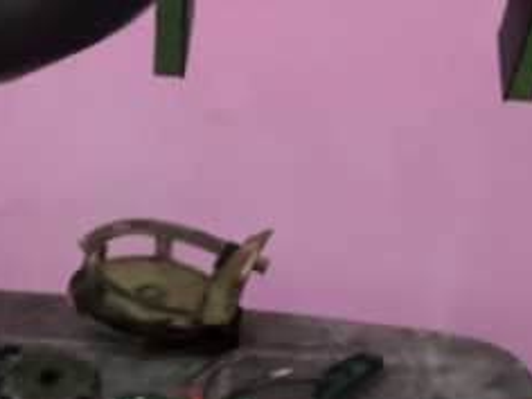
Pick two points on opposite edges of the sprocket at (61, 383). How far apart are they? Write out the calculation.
True size ≈ 5.9 cm
Edge pixels: (4, 378), (101, 387)
Size in the image = √((101 − 4)² + (387 − 378)²) = 97 px
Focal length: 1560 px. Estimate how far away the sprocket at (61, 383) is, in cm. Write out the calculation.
Distance from the camera = focal length × true size / size in the image = 1560 × 5.9 / 97 = 94.9 cm
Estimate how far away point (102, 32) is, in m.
0.282
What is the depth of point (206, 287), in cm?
100.0
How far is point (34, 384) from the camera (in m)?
0.944
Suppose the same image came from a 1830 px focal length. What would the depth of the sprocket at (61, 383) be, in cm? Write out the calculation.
Distance from the camera = focal length × true size / size in the image = 1830 × 5.9 / 97 = 111.3 cm
